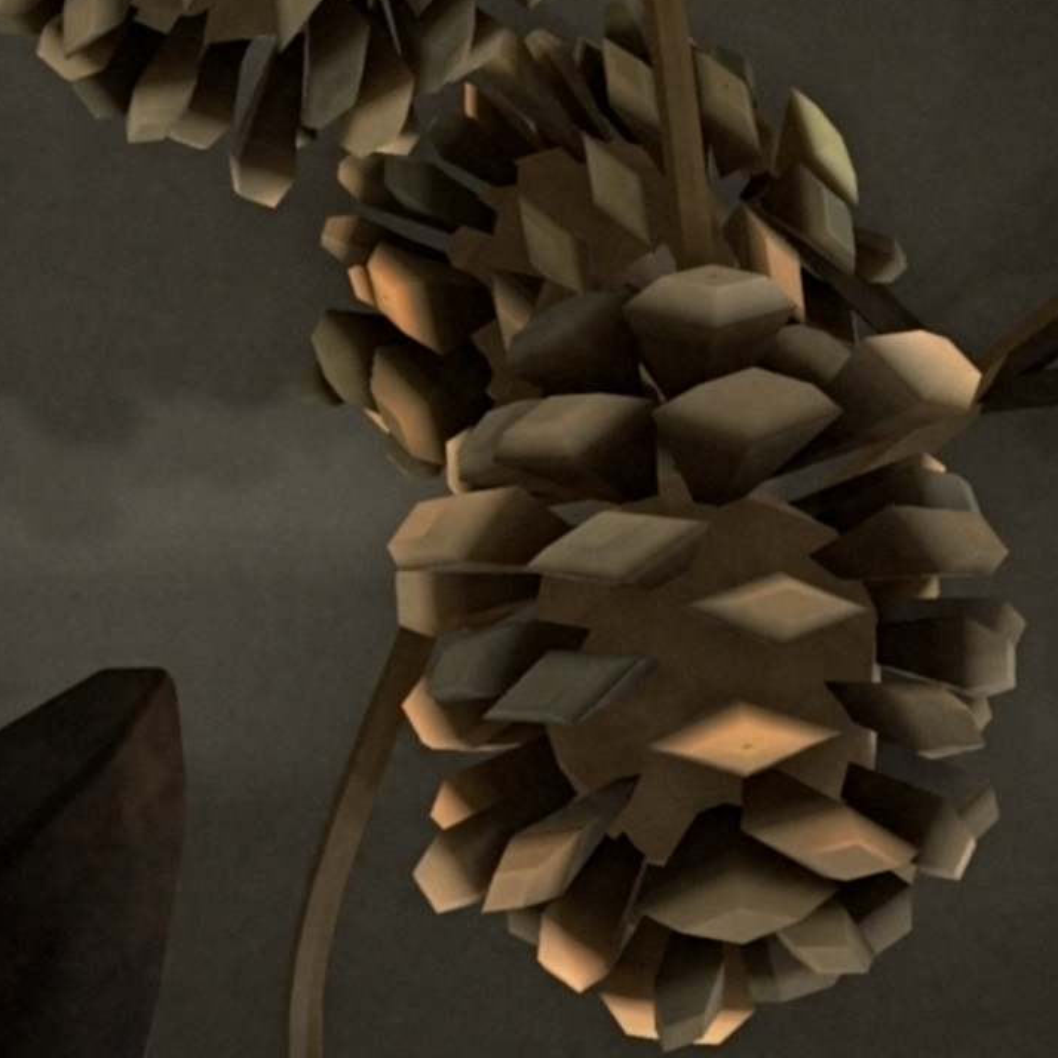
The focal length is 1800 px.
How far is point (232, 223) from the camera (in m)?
0.195
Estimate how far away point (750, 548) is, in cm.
12.1
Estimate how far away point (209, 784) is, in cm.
20.3
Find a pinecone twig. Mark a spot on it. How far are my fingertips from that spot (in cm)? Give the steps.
Where the fingertips would meet: pixel (696, 737), depth ≈ 11.0 cm
Pinecone twig: pixel (741, 767), depth ≈ 10.7 cm
Forward = object depth − fingertip depth = 10.7 − 11.0 = -0.3 cm
Right of the fingertips ≈ 0.2 cm
Down from the fingertips ≈ 0.1 cm
Total distance = √(forward² + right² + down²) = √((-0.3)² + 0.2² + 0.1²) = 0.4 cm
